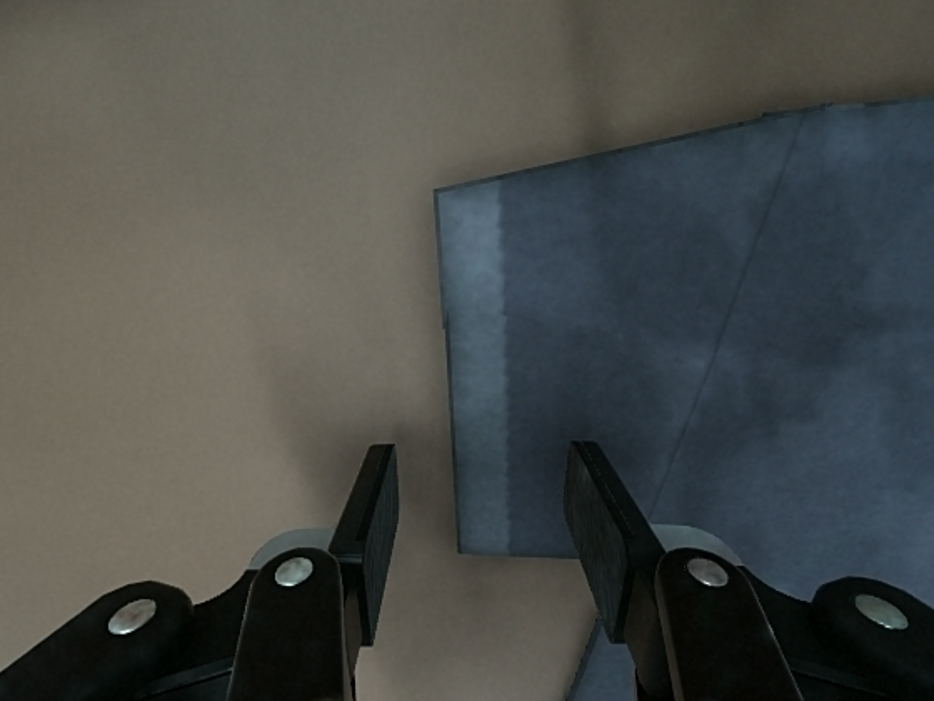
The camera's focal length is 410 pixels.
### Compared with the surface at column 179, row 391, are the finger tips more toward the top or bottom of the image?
Bottom

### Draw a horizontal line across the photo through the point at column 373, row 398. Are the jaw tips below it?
Yes

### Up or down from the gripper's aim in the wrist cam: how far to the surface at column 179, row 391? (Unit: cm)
1.7 centimeters up

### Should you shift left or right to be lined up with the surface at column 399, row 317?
Left

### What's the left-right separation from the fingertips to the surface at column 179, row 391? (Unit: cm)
8.0 centimeters left

